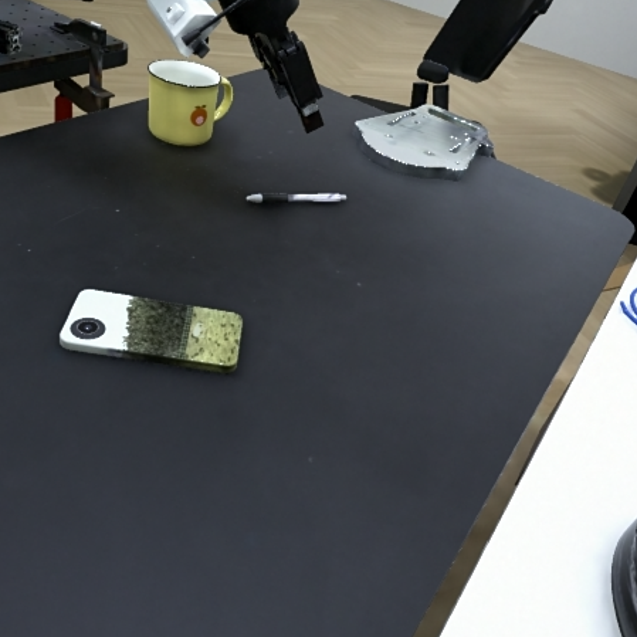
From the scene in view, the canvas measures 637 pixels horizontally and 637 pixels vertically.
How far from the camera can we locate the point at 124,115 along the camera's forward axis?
937 mm

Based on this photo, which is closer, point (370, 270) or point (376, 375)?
point (376, 375)

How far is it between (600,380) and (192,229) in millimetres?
474

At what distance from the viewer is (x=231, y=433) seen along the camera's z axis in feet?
1.699

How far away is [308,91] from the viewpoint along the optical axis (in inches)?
26.38

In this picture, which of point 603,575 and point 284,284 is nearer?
point 603,575

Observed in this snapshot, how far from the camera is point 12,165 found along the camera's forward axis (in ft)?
2.516

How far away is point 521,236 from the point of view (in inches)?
35.41

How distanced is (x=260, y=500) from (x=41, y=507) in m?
0.147

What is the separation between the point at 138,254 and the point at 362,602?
1.360 ft

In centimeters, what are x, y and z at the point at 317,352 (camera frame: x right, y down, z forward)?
(-0.1, 3.2, 61.8)

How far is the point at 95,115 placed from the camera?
0.918 m

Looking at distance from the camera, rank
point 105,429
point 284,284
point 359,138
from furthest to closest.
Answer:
point 359,138, point 284,284, point 105,429

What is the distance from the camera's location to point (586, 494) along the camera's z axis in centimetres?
57.7

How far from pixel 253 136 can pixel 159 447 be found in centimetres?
60.1

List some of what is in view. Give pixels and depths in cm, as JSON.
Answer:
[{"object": "silver metal plate", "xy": [437, 141], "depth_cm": 106.1}, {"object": "yellow enamel mug", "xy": [178, 117], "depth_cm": 86.5}]

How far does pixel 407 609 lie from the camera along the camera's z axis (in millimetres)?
431

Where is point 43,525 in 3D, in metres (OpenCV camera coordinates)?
(-0.178, 0.134, 0.422)
